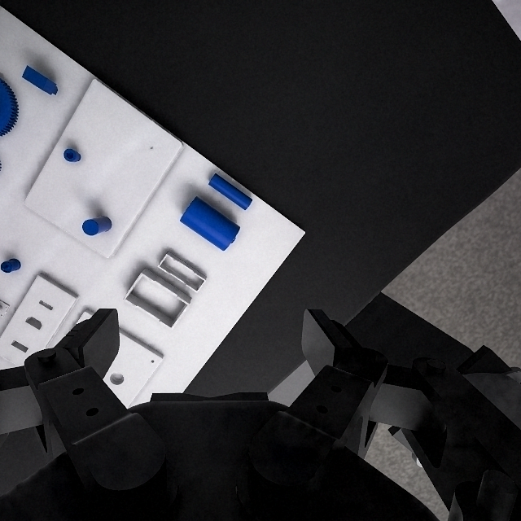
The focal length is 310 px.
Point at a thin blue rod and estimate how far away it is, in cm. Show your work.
Location: (238, 194)
Endpoints: (211, 178), (249, 205)
Size in pixels = sqrt((249 - 211)**2 + (205 - 178)**2) = 47 px
Real size ~ 5.0 cm
Distance = focal length * real size / size in pixels = 310 * 5.0 / 47 = 33.0 cm
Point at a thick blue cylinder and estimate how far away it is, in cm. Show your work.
Location: (217, 233)
Endpoints: (187, 207), (233, 240)
Size in pixels = sqrt((233 - 187)**2 + (240 - 207)**2) = 57 px
Real size ~ 5.9 cm
Distance = focal length * real size / size in pixels = 310 * 5.9 / 57 = 32.1 cm
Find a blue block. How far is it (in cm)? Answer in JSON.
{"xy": [32, 78], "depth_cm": 29.3}
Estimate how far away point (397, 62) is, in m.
0.328
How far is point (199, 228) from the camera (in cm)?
32.4
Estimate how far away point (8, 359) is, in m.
0.376
